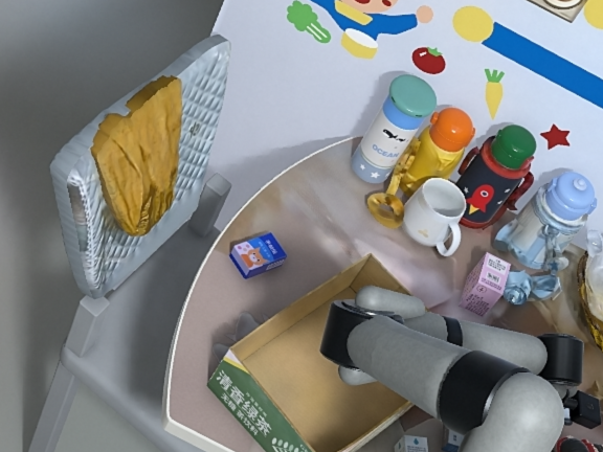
the light blue flask at pixel 542,246 depth value (centimetres): 199
point 537,396 or the white mug at pixel 424,209 farther away: white mug at pixel 424,209
depth at the navy flask at pixel 491,196 (centimetres): 198
camera-to-small blue box at pixel 259,254 distance (centimetres): 182
Distance (the small blue box at pixel 259,254, the orange yellow flask at pixel 428,155) (centimetres): 34
the orange yellow flask at pixel 428,155 depth (centimetres): 196
distance from camera to point 528,203 (centimetres): 200
